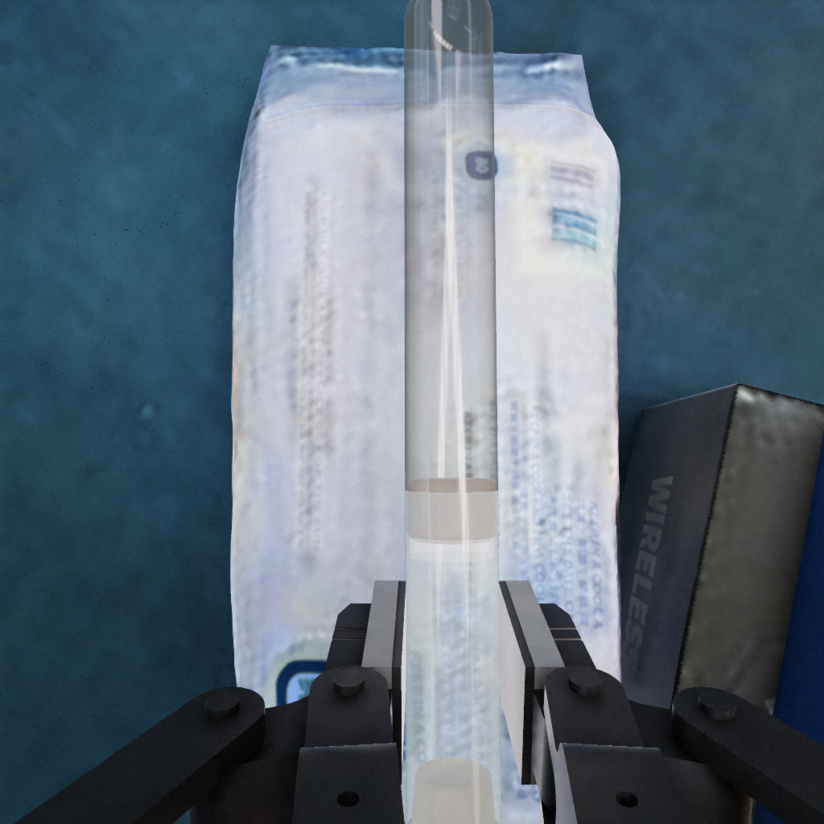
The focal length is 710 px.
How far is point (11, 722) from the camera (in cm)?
25.0
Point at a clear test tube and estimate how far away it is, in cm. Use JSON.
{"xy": [467, 657], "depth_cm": 14.1}
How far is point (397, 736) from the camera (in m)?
0.12
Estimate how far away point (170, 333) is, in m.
0.26
